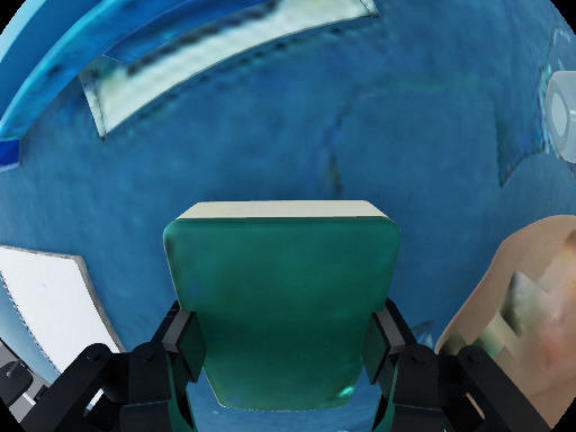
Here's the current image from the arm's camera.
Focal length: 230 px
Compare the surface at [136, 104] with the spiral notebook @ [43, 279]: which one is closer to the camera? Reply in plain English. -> Measured from the camera, the closer of the surface at [136, 104] and the spiral notebook @ [43, 279] is the surface at [136, 104].
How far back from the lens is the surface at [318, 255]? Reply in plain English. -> Measured from the camera, the surface at [318, 255] is 67 millimetres away.
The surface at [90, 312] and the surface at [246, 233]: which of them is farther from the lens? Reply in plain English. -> Looking at the surface at [90, 312] and the surface at [246, 233], the one further back is the surface at [90, 312].
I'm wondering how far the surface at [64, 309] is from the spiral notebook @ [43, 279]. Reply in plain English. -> The surface at [64, 309] lies at a distance from the spiral notebook @ [43, 279] of about 28 millimetres.
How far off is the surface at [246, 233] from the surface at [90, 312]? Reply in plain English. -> The surface at [90, 312] and the surface at [246, 233] are 138 millimetres apart.
